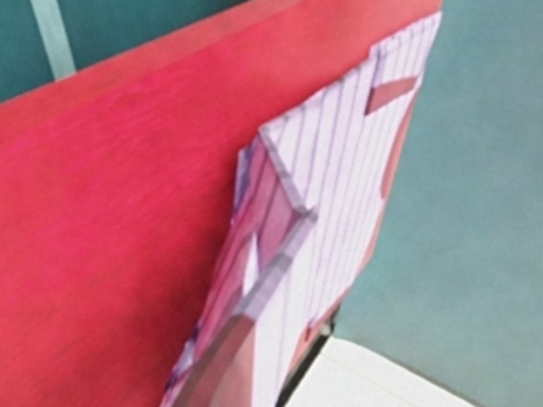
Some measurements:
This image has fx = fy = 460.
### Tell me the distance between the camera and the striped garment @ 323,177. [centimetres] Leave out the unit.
32.1

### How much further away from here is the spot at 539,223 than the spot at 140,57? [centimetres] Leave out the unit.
45.3

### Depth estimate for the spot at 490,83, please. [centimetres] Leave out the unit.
54.6

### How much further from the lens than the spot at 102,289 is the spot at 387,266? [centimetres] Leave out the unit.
62.5

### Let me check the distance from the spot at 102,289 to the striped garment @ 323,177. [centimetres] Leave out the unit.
19.0

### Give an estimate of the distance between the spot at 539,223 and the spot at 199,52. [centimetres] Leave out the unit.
57.8

